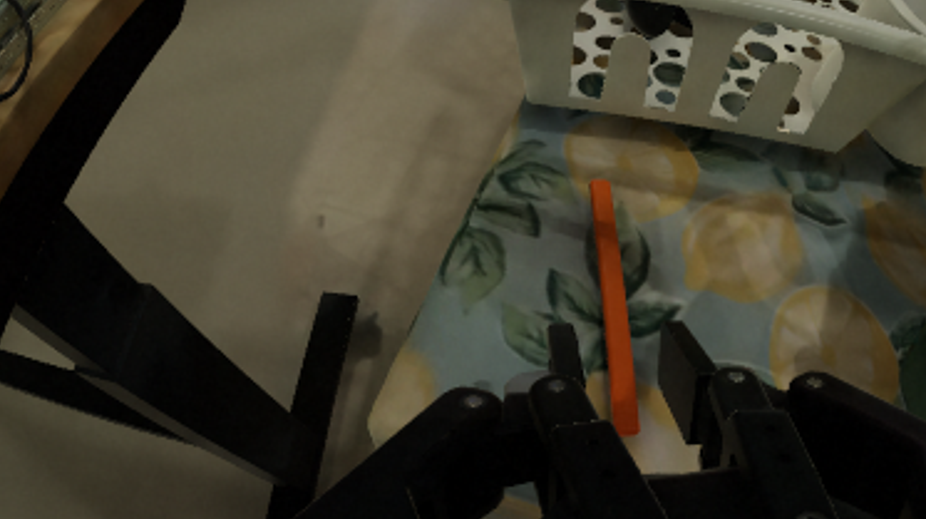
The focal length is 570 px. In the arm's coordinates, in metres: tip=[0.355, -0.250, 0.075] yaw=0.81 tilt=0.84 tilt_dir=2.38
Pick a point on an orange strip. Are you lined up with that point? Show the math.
Orange strip: pixel (626, 420)
Where the gripper would land if lowered vertically: (588, 422)
Offset right in the image ≈ 0.015 m
Offset up in the image ≈ -0.004 m
Image right, in the arm's axes = (cos(yaw), sin(yaw)) = (cos(0.81), sin(0.81)) = (0.689, 0.724)
Image up, in the arm's axes = (-sin(yaw), cos(yaw)) = (-0.724, 0.689)
Move = offset right × image right + offset up × image up = 0.015 × (0.689, 0.724) + (-0.004) × (-0.724, 0.689) = (0.013, 0.008) m
New position = tip + move = (0.355, -0.250) + (0.013, 0.008) = (0.368, -0.242) m
Length of the move = √(0.013² + 0.008²) = 0.015 m
Lined up (within 0.02 m)? 0.015 < 0.02, so yes
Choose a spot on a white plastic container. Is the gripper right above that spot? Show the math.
White plastic container: pixel (919, 105)
Where the gripper would land if lowered vertically: (588, 422)
Offset right in the image ≈ 0.202 m
Offset up in the image ≈ 0.144 m
Image right, in the arm's axes = (cos(yaw), sin(yaw)) = (cos(0.81), sin(0.81)) = (0.689, 0.724)
Image up, in the arm's axes = (-sin(yaw), cos(yaw)) = (-0.724, 0.689)
Move = offset right × image right + offset up × image up = 0.202 × (0.689, 0.724) + 0.144 × (-0.724, 0.689) = (0.035, 0.245) m
New position = tip + move = (0.355, -0.250) + (0.035, 0.245) = (0.390, -0.005) m
Length of the move = √(0.035² + 0.245²) = 0.247 m
Lined up (within 0.02 m)? 0.247 ≥ 0.02, so no
